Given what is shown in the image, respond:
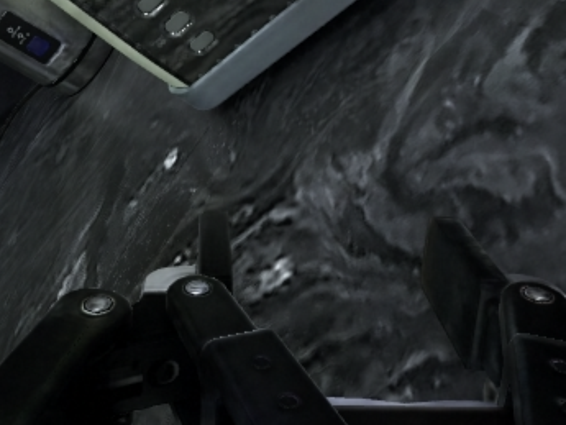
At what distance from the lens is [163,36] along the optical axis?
29.6 centimetres

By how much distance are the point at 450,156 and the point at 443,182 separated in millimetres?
10

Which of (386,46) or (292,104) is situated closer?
(386,46)

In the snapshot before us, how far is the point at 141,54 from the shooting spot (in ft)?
0.998

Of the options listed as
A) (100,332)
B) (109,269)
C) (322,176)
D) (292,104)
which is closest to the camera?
(100,332)

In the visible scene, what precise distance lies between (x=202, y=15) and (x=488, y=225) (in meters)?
0.163

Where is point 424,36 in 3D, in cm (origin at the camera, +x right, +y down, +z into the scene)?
(6.0, -7.5, 26.4)

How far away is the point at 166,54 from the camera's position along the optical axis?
0.305m

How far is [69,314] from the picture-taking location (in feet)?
0.356

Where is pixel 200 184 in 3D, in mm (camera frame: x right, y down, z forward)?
(-45, -15, 334)

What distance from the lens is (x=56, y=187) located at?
46.6cm

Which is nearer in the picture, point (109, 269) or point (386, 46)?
point (386, 46)

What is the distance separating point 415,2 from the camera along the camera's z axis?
10.84 inches

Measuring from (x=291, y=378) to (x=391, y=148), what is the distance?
0.570ft

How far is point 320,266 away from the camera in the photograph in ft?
0.833

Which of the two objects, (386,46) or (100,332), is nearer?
(100,332)

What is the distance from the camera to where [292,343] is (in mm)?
248

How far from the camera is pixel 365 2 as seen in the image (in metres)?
0.299

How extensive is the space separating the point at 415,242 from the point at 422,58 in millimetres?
82

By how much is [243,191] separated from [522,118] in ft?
0.445

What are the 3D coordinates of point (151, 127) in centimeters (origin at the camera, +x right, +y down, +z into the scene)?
(-8.7, -5.6, 39.9)

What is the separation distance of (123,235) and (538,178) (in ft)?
0.790

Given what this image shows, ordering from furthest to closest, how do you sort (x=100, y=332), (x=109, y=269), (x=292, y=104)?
(x=109, y=269) > (x=292, y=104) > (x=100, y=332)
